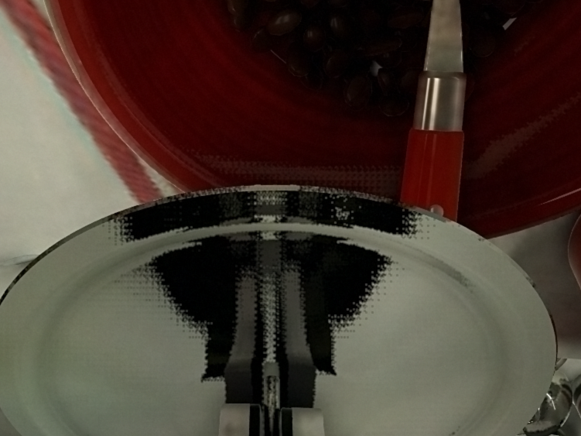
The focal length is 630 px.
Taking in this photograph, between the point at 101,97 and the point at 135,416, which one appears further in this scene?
the point at 101,97

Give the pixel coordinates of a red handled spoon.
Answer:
(436, 178)

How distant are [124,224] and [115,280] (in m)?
0.01

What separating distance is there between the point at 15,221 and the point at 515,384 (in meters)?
0.19

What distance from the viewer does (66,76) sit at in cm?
19.7

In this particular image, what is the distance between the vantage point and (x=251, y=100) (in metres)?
0.19

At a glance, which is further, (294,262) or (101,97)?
(101,97)

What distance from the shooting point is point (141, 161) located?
22.2cm

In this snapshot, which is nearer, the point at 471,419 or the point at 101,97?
the point at 471,419

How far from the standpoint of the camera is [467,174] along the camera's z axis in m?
0.19

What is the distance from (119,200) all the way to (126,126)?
0.276 ft

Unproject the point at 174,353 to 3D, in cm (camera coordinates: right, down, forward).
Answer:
(-1.8, 2.1, 10.0)

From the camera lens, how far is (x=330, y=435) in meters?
0.12

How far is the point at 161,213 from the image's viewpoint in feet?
0.27

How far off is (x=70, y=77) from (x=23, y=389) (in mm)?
118

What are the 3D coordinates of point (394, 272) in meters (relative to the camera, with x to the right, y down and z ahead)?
(0.015, 0.008, 0.093)

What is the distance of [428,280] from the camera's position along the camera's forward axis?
95 millimetres

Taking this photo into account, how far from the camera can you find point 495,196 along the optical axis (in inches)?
7.20
